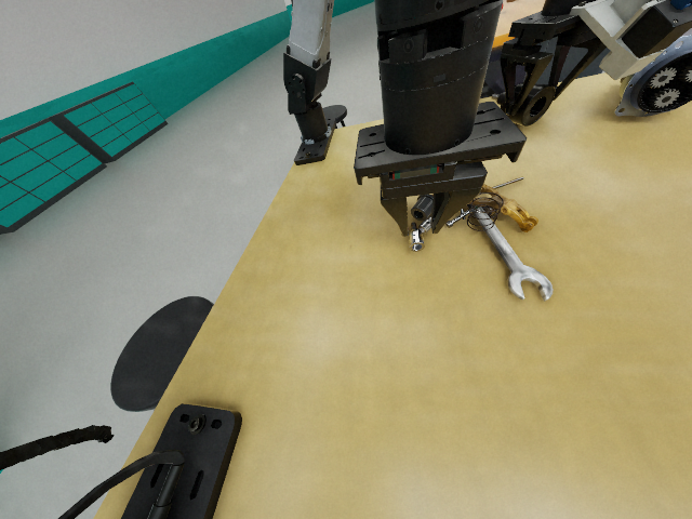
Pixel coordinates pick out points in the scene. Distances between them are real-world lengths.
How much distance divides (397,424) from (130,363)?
814 millimetres

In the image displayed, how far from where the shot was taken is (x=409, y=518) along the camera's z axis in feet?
0.407

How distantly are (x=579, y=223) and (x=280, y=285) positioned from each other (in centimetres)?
33.3

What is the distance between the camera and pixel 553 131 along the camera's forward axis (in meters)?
0.302

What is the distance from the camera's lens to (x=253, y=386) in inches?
7.54

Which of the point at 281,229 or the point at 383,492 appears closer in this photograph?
the point at 383,492

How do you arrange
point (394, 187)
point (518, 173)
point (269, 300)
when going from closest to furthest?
point (394, 187) → point (269, 300) → point (518, 173)

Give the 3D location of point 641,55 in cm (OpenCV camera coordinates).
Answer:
(28.5, -19.7, 19.6)

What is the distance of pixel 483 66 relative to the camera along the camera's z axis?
0.331ft

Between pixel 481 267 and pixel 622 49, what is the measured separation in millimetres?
260

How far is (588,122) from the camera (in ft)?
0.965

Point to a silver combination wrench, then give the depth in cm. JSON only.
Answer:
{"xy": [516, 277], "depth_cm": 18.5}

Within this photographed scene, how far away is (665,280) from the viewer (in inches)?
6.40

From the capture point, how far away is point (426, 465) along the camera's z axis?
13.5cm

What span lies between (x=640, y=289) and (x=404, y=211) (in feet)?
0.654

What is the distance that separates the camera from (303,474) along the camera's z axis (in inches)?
5.80

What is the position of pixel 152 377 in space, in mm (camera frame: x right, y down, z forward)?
(-517, 317, 543)

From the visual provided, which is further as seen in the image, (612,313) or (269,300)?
(269,300)
